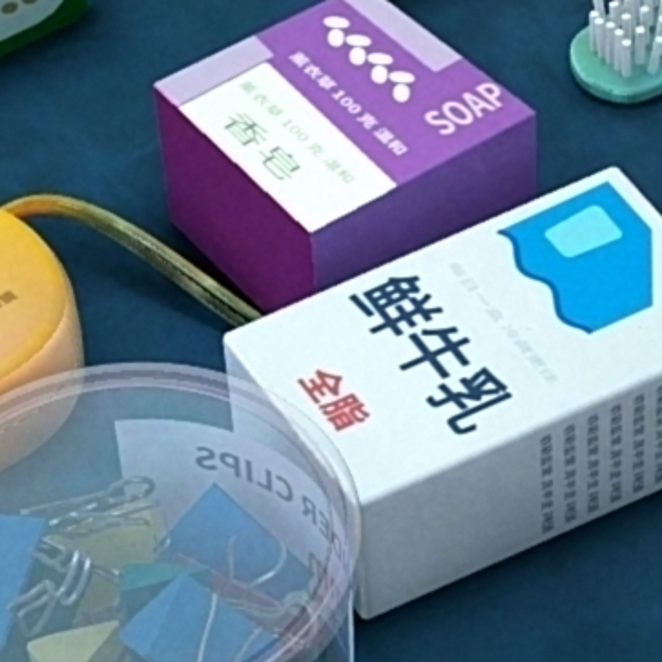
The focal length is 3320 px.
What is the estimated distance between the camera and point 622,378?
737 mm

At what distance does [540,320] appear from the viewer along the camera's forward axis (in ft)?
2.468

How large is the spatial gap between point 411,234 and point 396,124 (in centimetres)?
2.6

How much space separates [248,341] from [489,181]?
0.271 feet

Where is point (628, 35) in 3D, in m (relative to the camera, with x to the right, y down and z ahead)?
(0.078, -0.077, 0.866)

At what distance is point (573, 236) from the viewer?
0.771 meters

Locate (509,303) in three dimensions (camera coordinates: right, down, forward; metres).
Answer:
(0.041, -0.006, 0.757)

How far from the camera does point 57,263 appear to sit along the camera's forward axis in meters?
0.791

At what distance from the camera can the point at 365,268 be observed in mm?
789

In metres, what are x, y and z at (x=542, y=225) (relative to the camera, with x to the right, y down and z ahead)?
(0.049, -0.025, 0.774)

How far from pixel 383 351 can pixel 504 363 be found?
0.028 m

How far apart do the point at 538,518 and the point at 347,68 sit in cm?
13.0

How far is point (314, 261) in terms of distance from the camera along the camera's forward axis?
776 millimetres

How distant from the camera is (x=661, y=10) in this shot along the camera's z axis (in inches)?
34.21

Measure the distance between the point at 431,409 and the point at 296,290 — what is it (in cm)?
7.1

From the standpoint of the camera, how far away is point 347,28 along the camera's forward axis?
2.692 ft

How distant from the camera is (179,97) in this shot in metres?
0.805

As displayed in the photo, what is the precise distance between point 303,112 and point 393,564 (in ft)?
0.408

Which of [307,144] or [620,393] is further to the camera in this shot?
[307,144]
